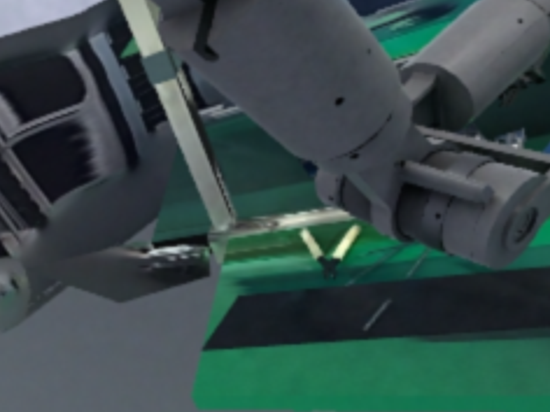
What is the distance between the camera and the spot at 474,203? No need to be exact.
Answer:
41 centimetres
Work out how far the spot at 516,294 is from the spot at 537,24. No need to be exact.
Answer:
33 centimetres
So how much further back is the spot at 299,131 than the spot at 322,8, then? No need to be exact.
Answer:
4 centimetres
Can you tell how much farther the camera is from the spot at 516,294 than from the spot at 292,147? No need to be exact.
Answer:
40 centimetres
